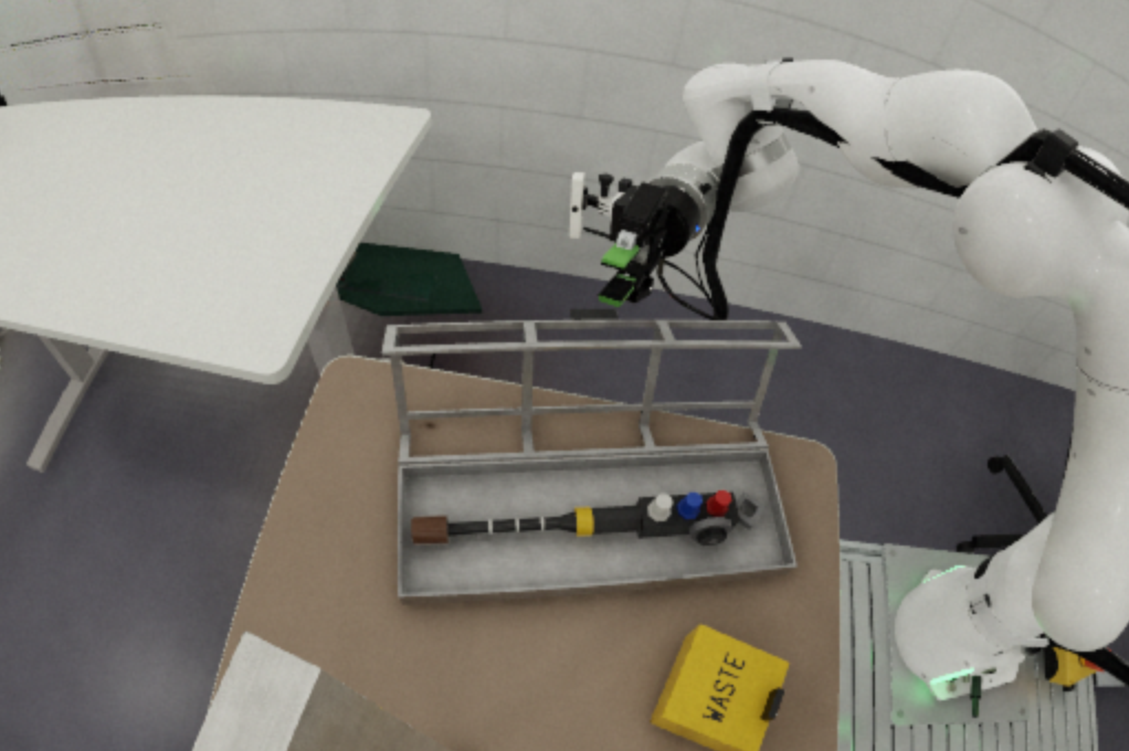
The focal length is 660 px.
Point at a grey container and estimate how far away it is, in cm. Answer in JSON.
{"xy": [626, 482], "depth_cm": 68.3}
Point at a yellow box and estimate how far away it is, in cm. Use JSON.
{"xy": [721, 679], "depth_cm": 54.6}
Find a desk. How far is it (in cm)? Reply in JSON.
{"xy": [87, 233], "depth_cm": 82.8}
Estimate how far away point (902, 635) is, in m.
0.779
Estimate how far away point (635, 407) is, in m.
0.687
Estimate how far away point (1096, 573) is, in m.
0.438
